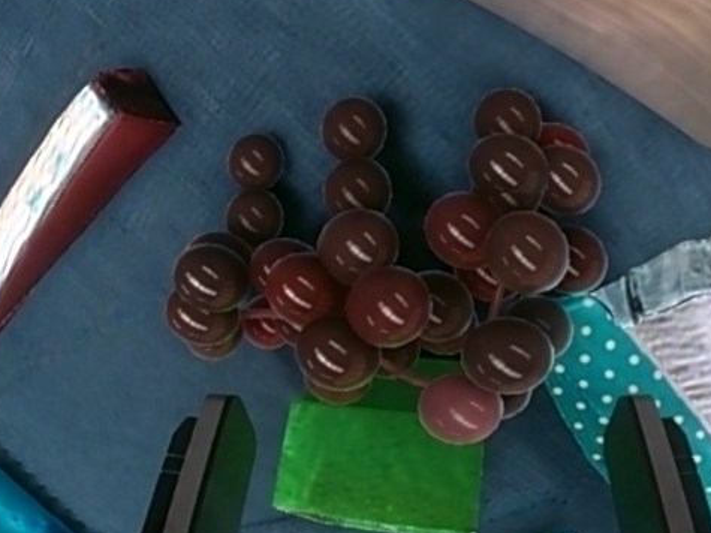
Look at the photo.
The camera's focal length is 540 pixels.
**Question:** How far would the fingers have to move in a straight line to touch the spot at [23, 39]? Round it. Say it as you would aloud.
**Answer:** twenty-two centimetres

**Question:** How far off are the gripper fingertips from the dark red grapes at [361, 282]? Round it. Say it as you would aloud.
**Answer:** three centimetres

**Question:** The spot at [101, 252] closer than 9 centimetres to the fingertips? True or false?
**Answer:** false

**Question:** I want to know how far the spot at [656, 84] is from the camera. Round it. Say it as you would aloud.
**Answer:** thirteen centimetres

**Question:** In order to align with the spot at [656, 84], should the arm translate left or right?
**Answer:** right

